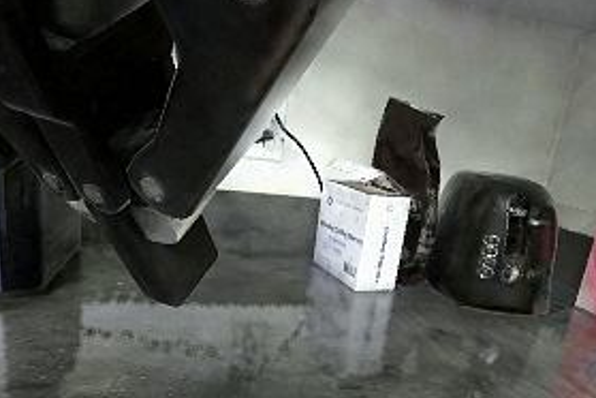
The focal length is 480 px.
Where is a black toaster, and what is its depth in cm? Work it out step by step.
Location: (494, 253)
Endpoints: (485, 309), (503, 173)
Size in pixels = √((503 - 485)² + (309 - 173)²) = 137 px
Real size ≈ 20.8 cm
Depth = focal length × real size / size in pixels = 480 × 20.8 / 137 = 72.9 cm
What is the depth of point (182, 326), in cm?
51.5
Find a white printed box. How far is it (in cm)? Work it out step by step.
Location: (366, 227)
Endpoints: (347, 284), (372, 167)
Size in pixels = √((372 - 347)² + (284 - 167)²) = 120 px
Real size ≈ 17.6 cm
Depth = focal length × real size / size in pixels = 480 × 17.6 / 120 = 70.4 cm
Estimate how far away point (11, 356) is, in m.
0.415
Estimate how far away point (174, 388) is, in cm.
40.1
